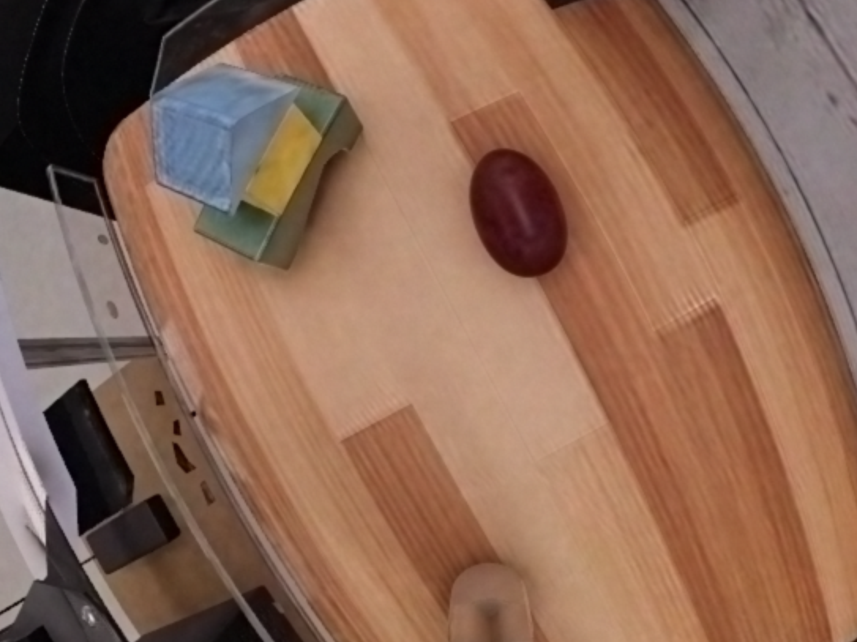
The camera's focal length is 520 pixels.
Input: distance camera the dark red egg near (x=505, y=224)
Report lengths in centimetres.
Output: approx. 16.7 centimetres
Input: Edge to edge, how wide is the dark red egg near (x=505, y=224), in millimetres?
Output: approx. 32 millimetres
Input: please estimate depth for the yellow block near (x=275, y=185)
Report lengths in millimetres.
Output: approx. 137 millimetres
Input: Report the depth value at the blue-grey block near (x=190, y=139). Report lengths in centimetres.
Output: approx. 10.7 centimetres
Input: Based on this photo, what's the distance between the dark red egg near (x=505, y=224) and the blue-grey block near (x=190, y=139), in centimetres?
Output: approx. 10.1 centimetres
